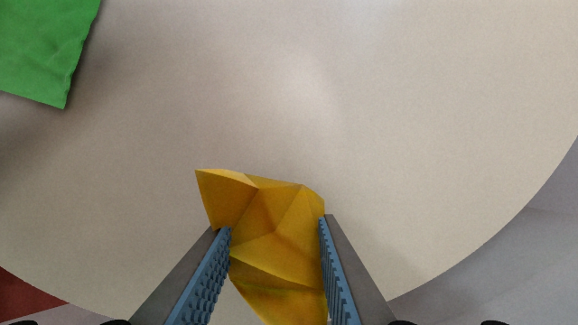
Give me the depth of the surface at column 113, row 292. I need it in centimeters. 20.5 cm
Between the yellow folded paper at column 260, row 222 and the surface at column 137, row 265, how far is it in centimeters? 17.5 cm
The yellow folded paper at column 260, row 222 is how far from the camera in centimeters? 11.1 cm
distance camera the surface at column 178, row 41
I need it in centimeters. 21.1 cm
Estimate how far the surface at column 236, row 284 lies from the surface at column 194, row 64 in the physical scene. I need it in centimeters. 20.0 cm
